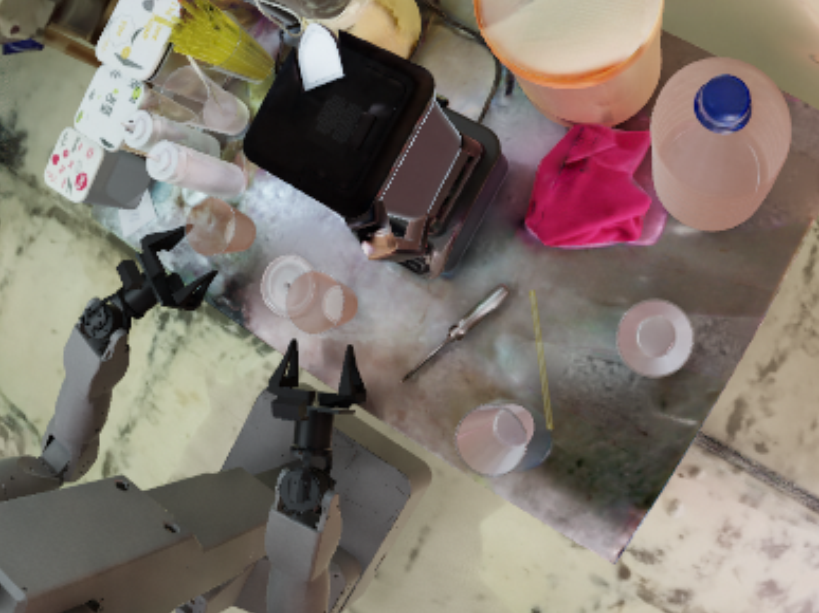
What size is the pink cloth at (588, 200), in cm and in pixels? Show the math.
Actual size ~ 16.9 cm
Edges: (588, 125), (588, 244)
Size in pixels = 244 - 125 = 119 px
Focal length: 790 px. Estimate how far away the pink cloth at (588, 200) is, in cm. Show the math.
Depth = focal length * actual size / size in pixels = 790 * 16.9 / 119 = 112.2 cm
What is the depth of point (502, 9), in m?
0.906
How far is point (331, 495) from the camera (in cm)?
109.6
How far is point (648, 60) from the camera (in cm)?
93.9
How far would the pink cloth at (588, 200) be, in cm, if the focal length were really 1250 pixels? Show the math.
Depth = focal length * actual size / size in pixels = 1250 * 16.9 / 119 = 177.5 cm
